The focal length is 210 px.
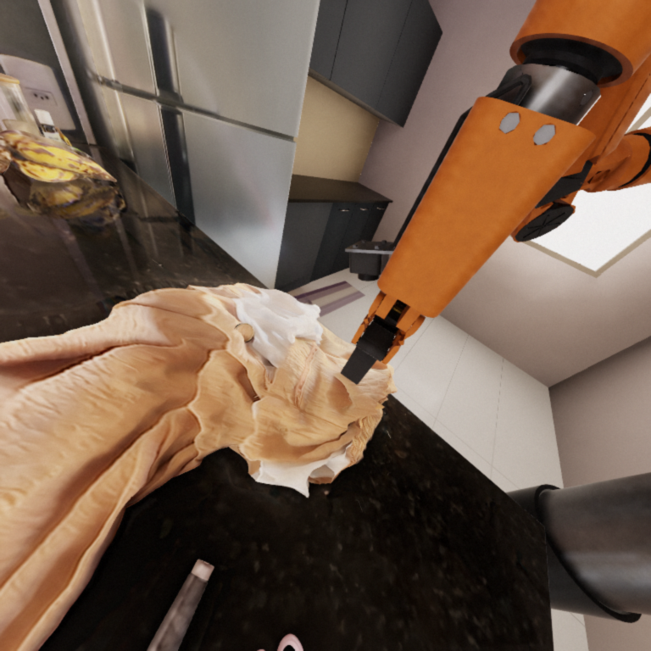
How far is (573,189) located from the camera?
0.725ft

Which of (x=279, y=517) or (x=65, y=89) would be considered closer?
(x=279, y=517)

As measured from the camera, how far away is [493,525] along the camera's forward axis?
246 mm

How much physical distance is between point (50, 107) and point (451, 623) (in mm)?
1216

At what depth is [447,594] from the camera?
19.4 centimetres

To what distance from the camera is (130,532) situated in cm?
16.4

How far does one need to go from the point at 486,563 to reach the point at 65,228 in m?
0.75

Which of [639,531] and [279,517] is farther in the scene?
[639,531]

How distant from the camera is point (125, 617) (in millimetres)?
140

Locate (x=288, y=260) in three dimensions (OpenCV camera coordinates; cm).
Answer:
(-32.8, -57.6, 190.9)

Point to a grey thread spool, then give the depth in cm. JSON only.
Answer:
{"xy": [177, 626], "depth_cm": 13.5}

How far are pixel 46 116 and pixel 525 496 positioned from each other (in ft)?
4.32

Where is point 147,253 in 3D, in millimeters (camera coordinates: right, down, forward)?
(-321, -129, 387)

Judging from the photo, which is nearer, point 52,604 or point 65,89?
point 52,604

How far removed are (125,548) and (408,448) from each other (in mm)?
283

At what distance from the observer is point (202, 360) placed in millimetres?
228

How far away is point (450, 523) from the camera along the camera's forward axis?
234mm

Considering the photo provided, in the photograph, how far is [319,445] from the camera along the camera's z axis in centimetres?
21.7
